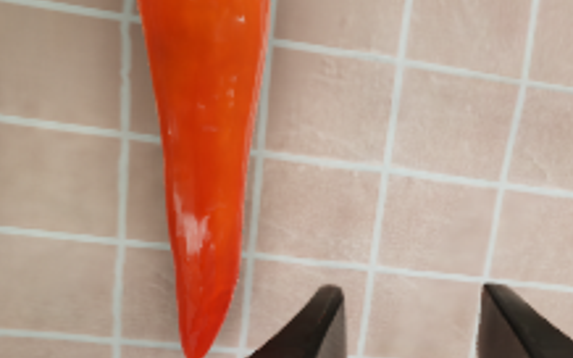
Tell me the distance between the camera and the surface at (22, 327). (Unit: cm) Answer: 20.5 cm
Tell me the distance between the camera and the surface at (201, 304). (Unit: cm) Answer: 17.6 cm
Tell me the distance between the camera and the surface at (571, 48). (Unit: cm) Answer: 17.5 cm
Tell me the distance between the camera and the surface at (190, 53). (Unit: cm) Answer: 15.5 cm
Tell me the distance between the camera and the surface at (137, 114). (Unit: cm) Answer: 19.6 cm
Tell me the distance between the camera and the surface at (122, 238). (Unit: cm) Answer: 20.0 cm
